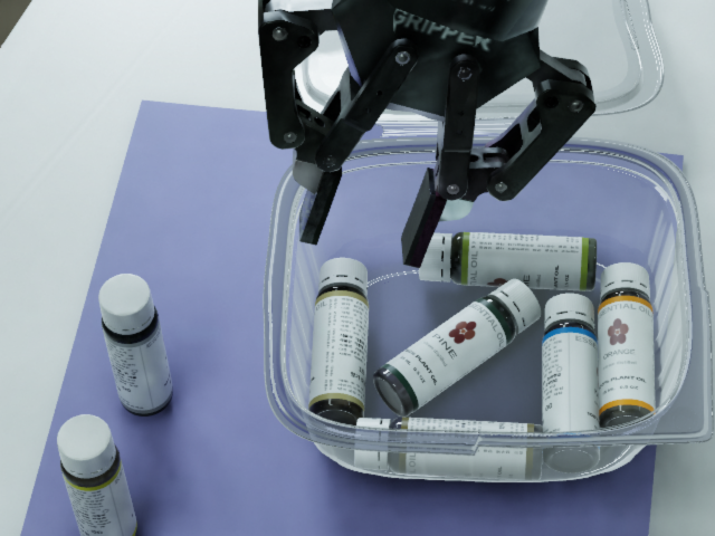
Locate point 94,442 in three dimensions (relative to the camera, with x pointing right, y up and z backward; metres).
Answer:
(-0.102, -0.068, -0.819)

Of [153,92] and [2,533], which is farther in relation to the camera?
[153,92]

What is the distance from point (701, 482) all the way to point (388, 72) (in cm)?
22.6

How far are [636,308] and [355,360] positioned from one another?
0.123 meters

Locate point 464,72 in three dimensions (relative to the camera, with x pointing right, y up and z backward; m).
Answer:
(0.041, 0.076, -0.816)

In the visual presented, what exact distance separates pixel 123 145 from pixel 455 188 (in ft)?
0.711

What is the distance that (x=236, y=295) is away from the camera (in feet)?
3.125

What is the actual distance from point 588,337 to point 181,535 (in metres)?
0.192

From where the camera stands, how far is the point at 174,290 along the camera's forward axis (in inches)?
37.61

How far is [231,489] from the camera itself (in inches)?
35.24

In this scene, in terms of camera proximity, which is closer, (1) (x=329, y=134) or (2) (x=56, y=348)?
(1) (x=329, y=134)

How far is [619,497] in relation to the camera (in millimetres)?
887

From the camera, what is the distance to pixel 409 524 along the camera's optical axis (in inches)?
34.75

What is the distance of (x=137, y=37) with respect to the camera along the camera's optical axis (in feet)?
3.431

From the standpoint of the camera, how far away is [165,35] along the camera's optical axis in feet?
3.432

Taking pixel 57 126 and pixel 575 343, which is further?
pixel 57 126

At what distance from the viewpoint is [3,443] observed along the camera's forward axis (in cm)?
91.4
